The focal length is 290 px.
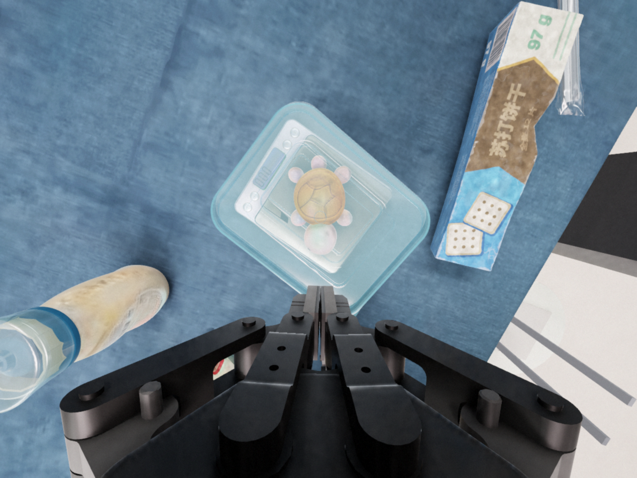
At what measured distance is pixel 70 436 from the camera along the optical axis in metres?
0.065

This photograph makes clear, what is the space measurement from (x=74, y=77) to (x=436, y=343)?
0.373 m

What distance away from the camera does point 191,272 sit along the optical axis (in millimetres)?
304

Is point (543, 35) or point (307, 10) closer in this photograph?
point (543, 35)

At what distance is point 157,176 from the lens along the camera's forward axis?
0.286m

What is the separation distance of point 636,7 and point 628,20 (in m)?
0.011

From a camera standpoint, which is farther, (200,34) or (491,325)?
(491,325)

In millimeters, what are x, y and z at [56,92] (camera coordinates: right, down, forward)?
(-250, -140, 273)

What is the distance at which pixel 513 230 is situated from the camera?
293 mm

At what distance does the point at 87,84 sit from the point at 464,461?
0.380 metres

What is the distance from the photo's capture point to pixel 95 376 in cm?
32.8

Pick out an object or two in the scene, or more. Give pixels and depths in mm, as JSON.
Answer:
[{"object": "cracker box", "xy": [475, 201], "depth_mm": 242}, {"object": "bottle", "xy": [126, 305], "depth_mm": 234}]

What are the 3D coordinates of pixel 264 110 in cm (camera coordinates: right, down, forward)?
(-5.2, -12.4, 27.4)

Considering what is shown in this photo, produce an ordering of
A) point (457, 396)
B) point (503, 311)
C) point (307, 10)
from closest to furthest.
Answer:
point (457, 396), point (307, 10), point (503, 311)

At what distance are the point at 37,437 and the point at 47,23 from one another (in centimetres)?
45.5

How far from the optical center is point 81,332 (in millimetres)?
199

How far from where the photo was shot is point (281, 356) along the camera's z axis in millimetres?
78

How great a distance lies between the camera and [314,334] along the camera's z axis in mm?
121
